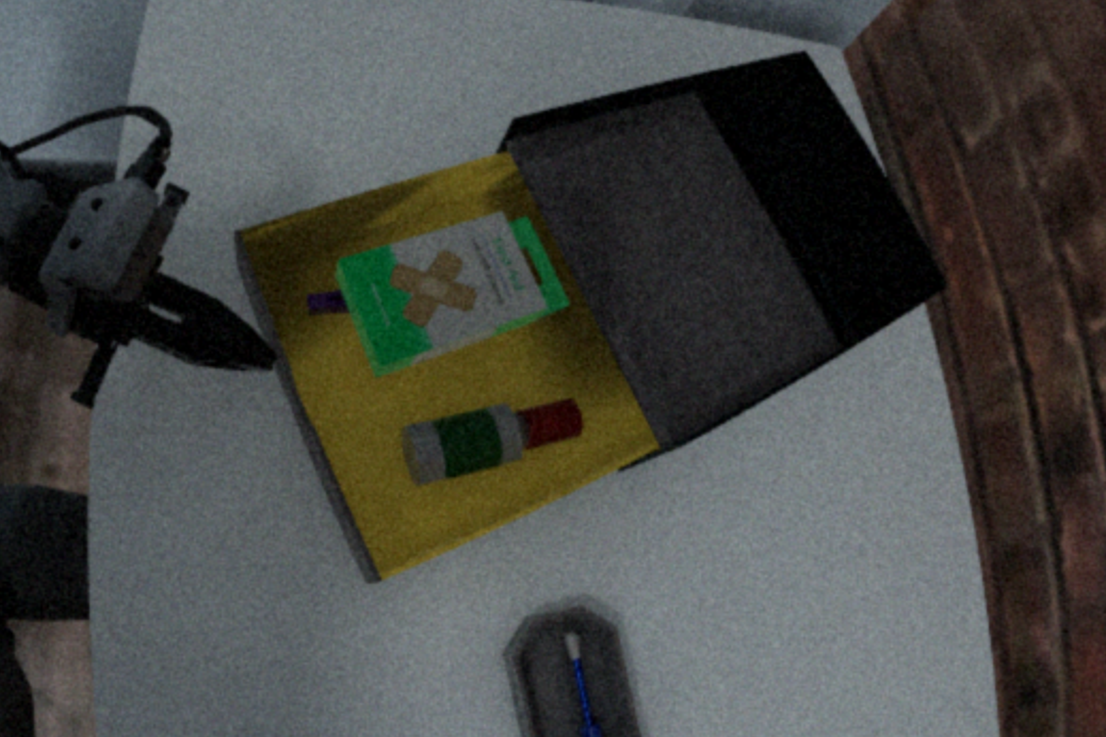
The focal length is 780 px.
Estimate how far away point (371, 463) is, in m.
0.41
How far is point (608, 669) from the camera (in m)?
0.40
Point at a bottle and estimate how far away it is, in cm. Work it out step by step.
Pixel: (489, 427)
Edges: (405, 458), (528, 427)
Span in pixels = √((528 - 405)² + (458 - 427)²) = 127 px
Physical span ≈ 6.8 cm
Distance = focal length · physical span / span in pixels = 780 · 6.8 / 127 = 41.8 cm
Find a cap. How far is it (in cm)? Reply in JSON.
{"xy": [553, 418], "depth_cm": 42.1}
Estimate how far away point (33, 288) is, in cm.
32.5
